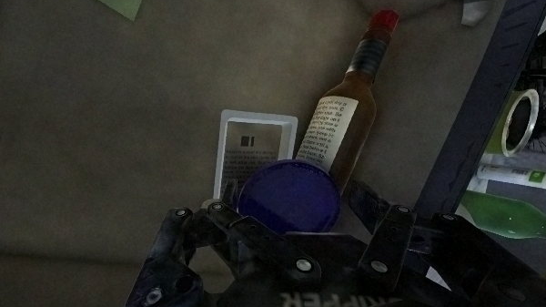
Would moving the gripper 5 cm in its pointing direction leave it still before the spot at x=496, y=212? Return a boolean.
Answer: True
How far sideways, vertically and forward or back is the brown sauce bottle located at x=354, y=109 from the tool tip? I need it in cm. Reply in plain English.
Answer: 5 cm right, 5 cm up and 2 cm forward in the hand's frame.
Does the white cylindrical container located at x=521, y=177 appear on the left or right relative to the tool tip? Answer in a sentence.
Answer: It's right for the white cylindrical container located at x=521, y=177.
which direction should the robot hand go, and how much, to face the spot at x=496, y=212 straight on
I need it in cm. Answer in a sentence.
Answer: That's 27 cm right and 7 cm down.
what in-plane offset gets the end effector aligned with the spot at x=508, y=215 in the wrist cam view
I need it in cm. Answer in a sentence.
Answer: Move the gripper 28 cm right and 7 cm down.
Given the gripper's current pointing direction, how far ahead of the fingertips is the white cylindrical container located at x=521, y=177? I need it in cm. Answer in a sentence.
Answer: It's 17 cm.
